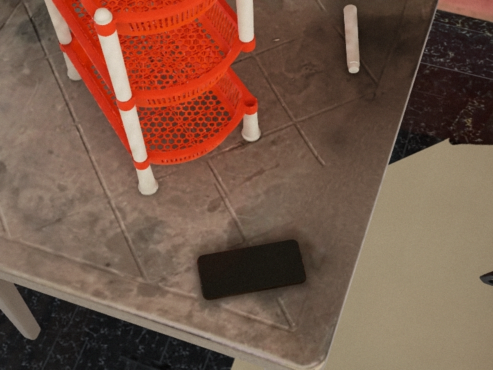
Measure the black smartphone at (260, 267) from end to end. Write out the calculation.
Real size ≈ 16.3 cm
Opposite edges: (199, 278), (302, 260)
Size in pixels = √((302 − 199)² + (278 − 260)²) = 105 px
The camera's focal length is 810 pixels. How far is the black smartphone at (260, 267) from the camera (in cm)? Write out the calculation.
Depth = focal length × real size ÷ size in pixels = 810 × 16.3 ÷ 105 = 125.7 cm
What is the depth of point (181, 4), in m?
1.004
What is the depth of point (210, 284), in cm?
124.0
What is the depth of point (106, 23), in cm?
99.1
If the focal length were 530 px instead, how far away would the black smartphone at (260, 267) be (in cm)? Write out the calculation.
Depth = focal length × real size ÷ size in pixels = 530 × 16.3 ÷ 105 = 82.3 cm
